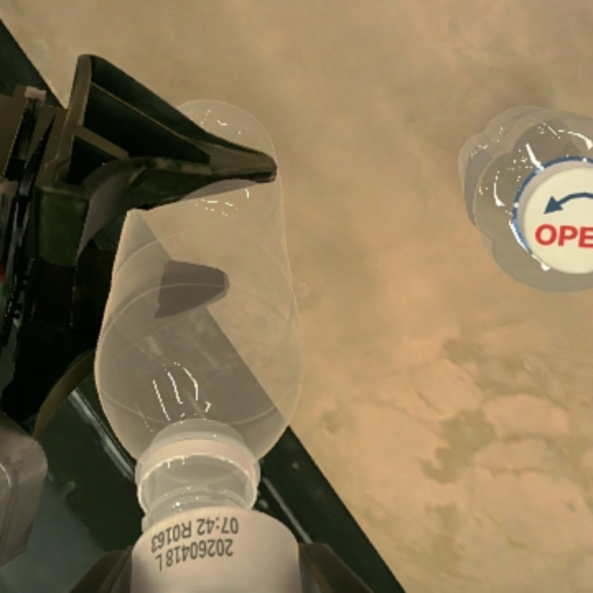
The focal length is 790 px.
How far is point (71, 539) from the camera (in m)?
0.497
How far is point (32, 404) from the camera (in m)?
0.250
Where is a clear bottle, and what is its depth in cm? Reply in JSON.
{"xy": [210, 275], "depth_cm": 22.9}
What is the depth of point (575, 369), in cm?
40.7
